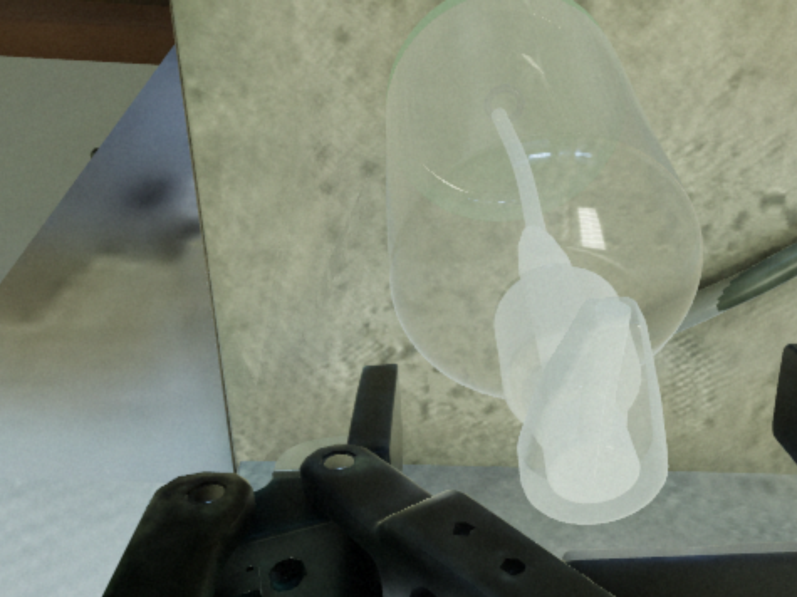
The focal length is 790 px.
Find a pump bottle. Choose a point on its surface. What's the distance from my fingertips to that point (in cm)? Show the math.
Where the fingertips would meet: pixel (578, 377), depth ≈ 17.3 cm
Pump bottle: pixel (531, 270), depth ≈ 16.4 cm
Forward = object depth - fingertip depth = 16.4 - 17.3 = -0.9 cm
Right of the fingertips ≈ -1.1 cm
Down from the fingertips ≈ -2.2 cm
Distance = √(forward² + right² + down²) = √((-0.9)² + (-1.1)² + (-2.2)²) = 2.6 cm
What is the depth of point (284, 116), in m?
0.271
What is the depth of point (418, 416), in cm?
35.9
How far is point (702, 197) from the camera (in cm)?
29.4
